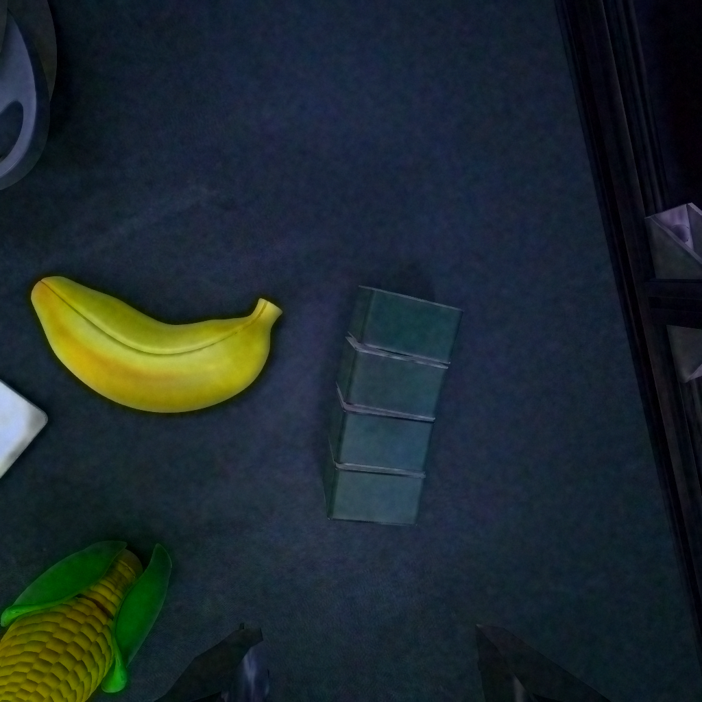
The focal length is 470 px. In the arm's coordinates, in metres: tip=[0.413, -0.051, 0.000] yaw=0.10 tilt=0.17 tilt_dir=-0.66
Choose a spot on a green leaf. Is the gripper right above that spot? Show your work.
Green leaf: pixel (77, 574)
Where the gripper would land: (344, 513)
Offset right in the image ≈ -0.102 m
Offset up in the image ≈ -0.019 m
Image right, in the arm's axes = (cos(yaw), sin(yaw)) = (cos(0.10), sin(0.10)) = (0.995, 0.100)
Image up, in the arm's axes = (-sin(yaw), cos(yaw)) = (-0.100, 0.995)
Move = offset right × image right + offset up × image up = -0.102 × (0.995, 0.100) + (-0.019) × (-0.100, 0.995) = (-0.100, -0.029) m
New position = tip + move = (0.413, -0.051) + (-0.100, -0.029) = (0.313, -0.080) m
Distance to move = √((-0.100)² + (-0.029)²) = 0.104 m
Lined up (within 0.02 m)? 0.104 ≥ 0.02, so no
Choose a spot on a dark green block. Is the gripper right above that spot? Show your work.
Dark green block: pixel (384, 328)
Where the gripper would land: (344, 513)
Offset right in the image ≈ 0.015 m
Offset up in the image ≈ 0.074 m
Image right, in the arm's axes = (cos(yaw), sin(yaw)) = (cos(0.10), sin(0.10)) = (0.995, 0.100)
Image up, in the arm's axes = (-sin(yaw), cos(yaw)) = (-0.100, 0.995)
Move = offset right × image right + offset up × image up = 0.015 × (0.995, 0.100) + 0.074 × (-0.100, 0.995) = (0.008, 0.075) m
New position = tip + move = (0.413, -0.051) + (0.008, 0.075) = (0.421, 0.024) m
Distance to move = √(0.008² + 0.075²) = 0.075 m
Lined up (within 0.02 m)? 0.075 ≥ 0.02, so no
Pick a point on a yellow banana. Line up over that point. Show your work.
Yellow banana: pixel (162, 369)
Where the gripper would land: (344, 513)
Offset right in the image ≈ -0.066 m
Offset up in the image ≈ 0.059 m
Image right, in the arm's axes = (cos(yaw), sin(yaw)) = (cos(0.10), sin(0.10)) = (0.995, 0.100)
Image up, in the arm's axes = (-sin(yaw), cos(yaw)) = (-0.100, 0.995)
Move = offset right × image right + offset up × image up = -0.066 × (0.995, 0.100) + 0.059 × (-0.100, 0.995) = (-0.072, 0.052) m
New position = tip + move = (0.413, -0.051) + (-0.072, 0.052) = (0.341, 0.001) m
Distance to move = √((-0.072)² + 0.052²) = 0.089 m
Lined up before moving (within 0.02 m)? 0.089 ≥ 0.02, so no
